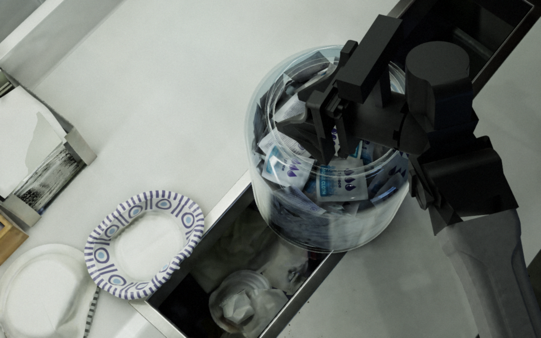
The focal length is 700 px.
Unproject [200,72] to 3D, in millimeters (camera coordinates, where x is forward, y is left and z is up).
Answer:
(1070, 107, 148)

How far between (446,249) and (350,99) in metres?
0.164

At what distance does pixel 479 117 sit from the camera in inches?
40.44

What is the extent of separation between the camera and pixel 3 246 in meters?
0.953

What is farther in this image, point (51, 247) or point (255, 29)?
point (255, 29)

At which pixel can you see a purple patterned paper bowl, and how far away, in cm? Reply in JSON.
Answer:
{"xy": [139, 233], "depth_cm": 98.5}

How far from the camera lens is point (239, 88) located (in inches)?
41.68

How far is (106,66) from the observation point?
108.0 centimetres

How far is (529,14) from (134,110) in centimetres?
62.7

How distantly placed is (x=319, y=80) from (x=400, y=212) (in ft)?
0.944

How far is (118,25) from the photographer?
1104 mm

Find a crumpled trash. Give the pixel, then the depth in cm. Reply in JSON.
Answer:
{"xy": [239, 306], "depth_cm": 109.8}

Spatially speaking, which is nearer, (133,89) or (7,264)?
(7,264)

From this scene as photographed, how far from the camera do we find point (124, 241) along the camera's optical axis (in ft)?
3.218

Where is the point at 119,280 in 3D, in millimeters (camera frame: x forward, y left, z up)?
(955, 207, -153)

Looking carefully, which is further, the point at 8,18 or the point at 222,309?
the point at 222,309

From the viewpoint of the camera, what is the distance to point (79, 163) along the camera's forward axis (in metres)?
1.023

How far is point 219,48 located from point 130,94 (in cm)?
15.4

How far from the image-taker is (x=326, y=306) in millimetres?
946
